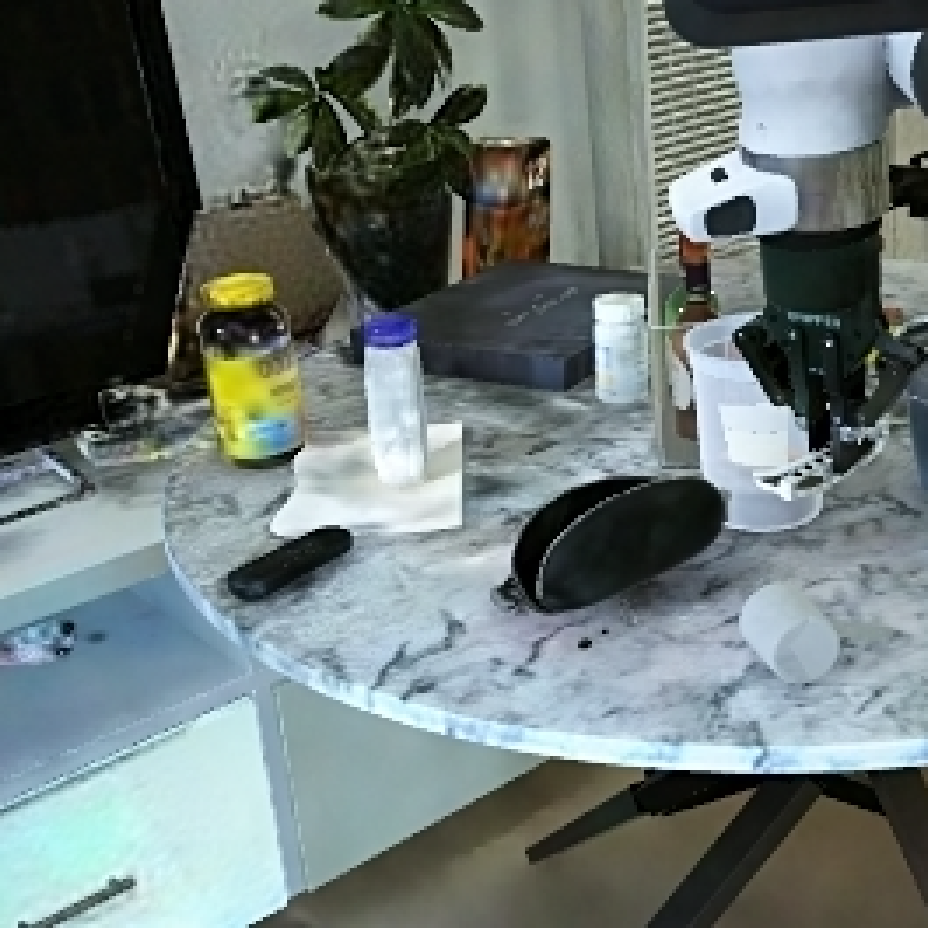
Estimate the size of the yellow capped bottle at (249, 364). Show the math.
Physical span ≈ 14.2 cm
Opposite edges: (240, 308), (267, 468)
Span in pixels = √((267 − 240)² + (468 − 308)²) = 162 px
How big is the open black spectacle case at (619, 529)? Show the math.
Physical span ≈ 17.0 cm
Opposite edges: (490, 594), (712, 483)
Span in pixels = √((712 − 490)² + (594 − 483)²) = 248 px
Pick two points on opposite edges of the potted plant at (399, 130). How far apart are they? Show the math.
Physical span ≈ 25.1 cm
Opposite edges: (305, 176), (486, 89)
Span in pixels = √((486 − 305)² + (176 − 89)²) = 201 px
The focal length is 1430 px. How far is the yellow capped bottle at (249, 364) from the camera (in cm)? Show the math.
Depth = focal length × physical span / span in pixels = 1430 × 14.2 / 162 = 125.3 cm
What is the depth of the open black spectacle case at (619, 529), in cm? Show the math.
Depth = focal length × physical span / span in pixels = 1430 × 17.0 / 248 = 98.0 cm
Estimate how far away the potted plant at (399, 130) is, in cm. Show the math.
Depth = focal length × physical span / span in pixels = 1430 × 25.1 / 201 = 178.6 cm
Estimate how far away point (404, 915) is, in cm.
178.1
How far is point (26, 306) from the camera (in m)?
1.60
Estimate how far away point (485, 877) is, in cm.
183.7
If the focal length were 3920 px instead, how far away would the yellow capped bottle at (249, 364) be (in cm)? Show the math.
Depth = focal length × physical span / span in pixels = 3920 × 14.2 / 162 = 343.6 cm
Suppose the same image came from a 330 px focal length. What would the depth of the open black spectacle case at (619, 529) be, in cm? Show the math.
Depth = focal length × physical span / span in pixels = 330 × 17.0 / 248 = 22.6 cm
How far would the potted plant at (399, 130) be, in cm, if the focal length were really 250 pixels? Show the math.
Depth = focal length × physical span / span in pixels = 250 × 25.1 / 201 = 31.2 cm
